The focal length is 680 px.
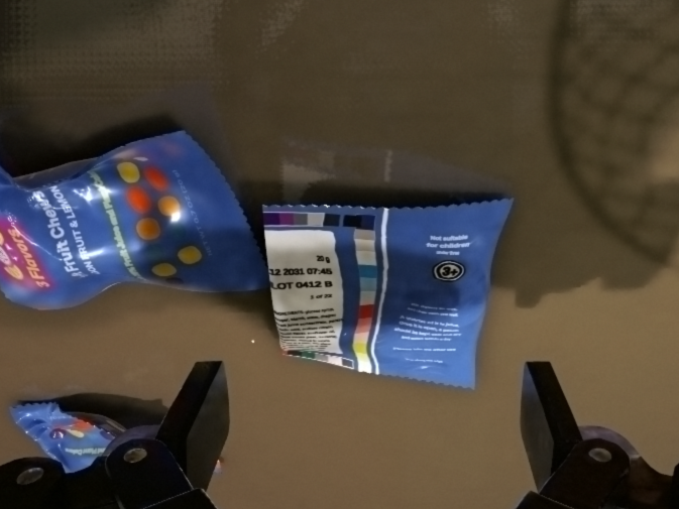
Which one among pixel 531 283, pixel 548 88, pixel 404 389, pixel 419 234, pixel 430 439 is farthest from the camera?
pixel 430 439

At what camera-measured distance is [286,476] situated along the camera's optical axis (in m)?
0.314

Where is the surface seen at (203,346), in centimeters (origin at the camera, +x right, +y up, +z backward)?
(-4.9, -3.3, -25.2)

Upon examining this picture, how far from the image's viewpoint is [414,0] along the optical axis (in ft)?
0.509

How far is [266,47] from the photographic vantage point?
6.59 inches

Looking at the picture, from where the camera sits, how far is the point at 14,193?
191mm

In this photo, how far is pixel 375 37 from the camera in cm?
16.2

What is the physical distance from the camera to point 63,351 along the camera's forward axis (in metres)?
0.261

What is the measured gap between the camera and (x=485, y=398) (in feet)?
0.853

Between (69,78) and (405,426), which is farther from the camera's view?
(405,426)

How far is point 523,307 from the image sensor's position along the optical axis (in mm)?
223

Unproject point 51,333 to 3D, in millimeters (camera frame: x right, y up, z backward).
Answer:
(-103, -28, -254)

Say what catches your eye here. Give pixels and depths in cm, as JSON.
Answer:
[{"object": "blue packet", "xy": [420, 276], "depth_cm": 20.2}]

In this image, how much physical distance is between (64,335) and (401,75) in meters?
0.161

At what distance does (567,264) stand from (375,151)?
73 mm

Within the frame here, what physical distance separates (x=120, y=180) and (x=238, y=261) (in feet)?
0.136

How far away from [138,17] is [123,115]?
3.0 centimetres
